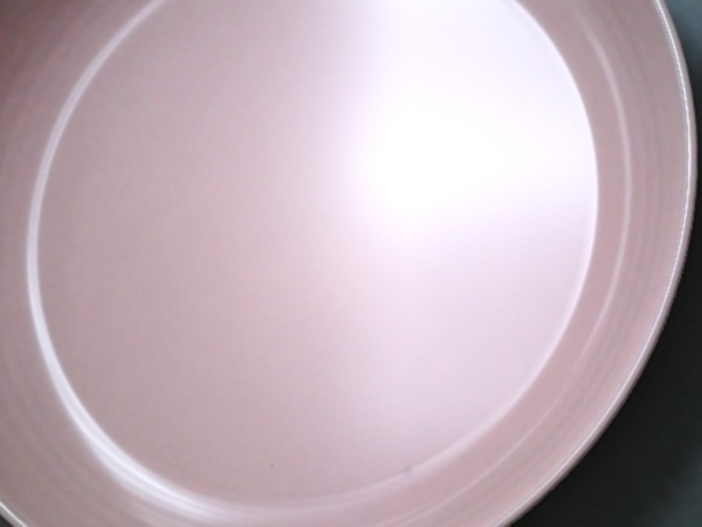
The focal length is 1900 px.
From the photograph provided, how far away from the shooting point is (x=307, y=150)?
1.537 feet

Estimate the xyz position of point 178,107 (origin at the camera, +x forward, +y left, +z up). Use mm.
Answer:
(483, 44, 40)

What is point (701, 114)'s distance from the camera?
17.42 inches

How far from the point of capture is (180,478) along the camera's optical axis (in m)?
0.457

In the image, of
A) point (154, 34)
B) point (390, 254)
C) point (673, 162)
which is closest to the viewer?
point (673, 162)

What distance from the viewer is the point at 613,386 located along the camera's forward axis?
0.413 m

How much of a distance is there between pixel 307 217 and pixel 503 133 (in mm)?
52

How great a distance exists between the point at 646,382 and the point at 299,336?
0.275 ft

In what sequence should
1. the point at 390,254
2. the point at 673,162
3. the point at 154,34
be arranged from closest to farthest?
1. the point at 673,162
2. the point at 390,254
3. the point at 154,34

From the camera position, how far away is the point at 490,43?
460 mm

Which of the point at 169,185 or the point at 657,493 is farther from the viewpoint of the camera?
the point at 169,185

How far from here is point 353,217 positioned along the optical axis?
460mm

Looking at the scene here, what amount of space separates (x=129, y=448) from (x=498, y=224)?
0.345 feet

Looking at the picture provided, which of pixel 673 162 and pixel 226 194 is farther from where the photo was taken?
pixel 226 194

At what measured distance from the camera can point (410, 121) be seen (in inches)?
18.17

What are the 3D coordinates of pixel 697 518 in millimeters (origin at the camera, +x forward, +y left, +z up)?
(419, -76, -56)

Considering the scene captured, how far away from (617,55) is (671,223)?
0.048 metres

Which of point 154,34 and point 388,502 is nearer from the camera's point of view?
point 388,502

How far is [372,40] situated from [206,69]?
0.044 m

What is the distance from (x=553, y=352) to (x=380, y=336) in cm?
4.2

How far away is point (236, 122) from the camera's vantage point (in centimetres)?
47.7

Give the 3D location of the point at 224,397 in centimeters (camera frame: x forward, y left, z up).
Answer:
(45.9, 3.1, -3.2)

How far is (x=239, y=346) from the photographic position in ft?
1.511
